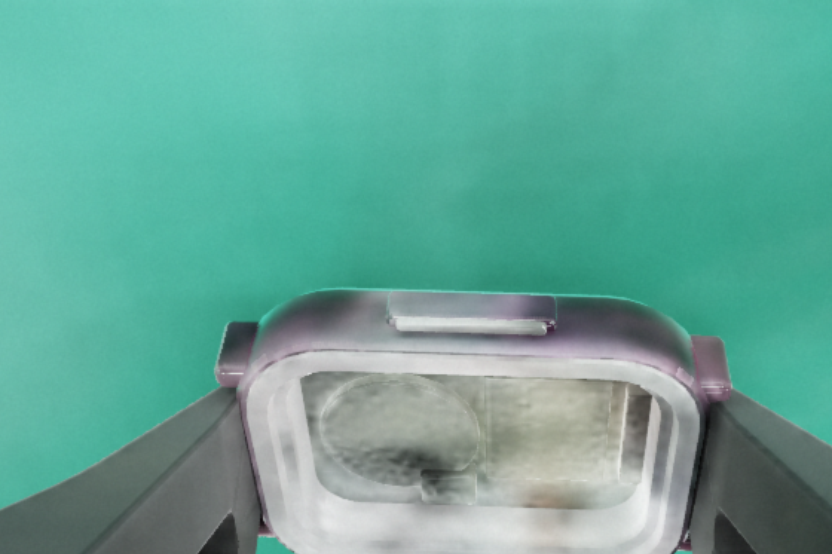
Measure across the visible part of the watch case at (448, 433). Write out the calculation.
True size: about 4.5 cm
Edge pixels: (242, 427), (707, 441)
Size in pixels = sqrt((707 - 242)^2 + (441 - 427)^2) = 465 px
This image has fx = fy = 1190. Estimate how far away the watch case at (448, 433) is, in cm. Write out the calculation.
Distance = focal length * true size / size in pixels = 1190 * 4.5 / 465 = 11.5 cm
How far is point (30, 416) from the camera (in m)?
0.164
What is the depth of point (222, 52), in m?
0.126
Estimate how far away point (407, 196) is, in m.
0.138
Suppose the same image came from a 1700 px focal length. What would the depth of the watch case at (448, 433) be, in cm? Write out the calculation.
Distance = focal length * true size / size in pixels = 1700 * 4.5 / 465 = 16.5 cm
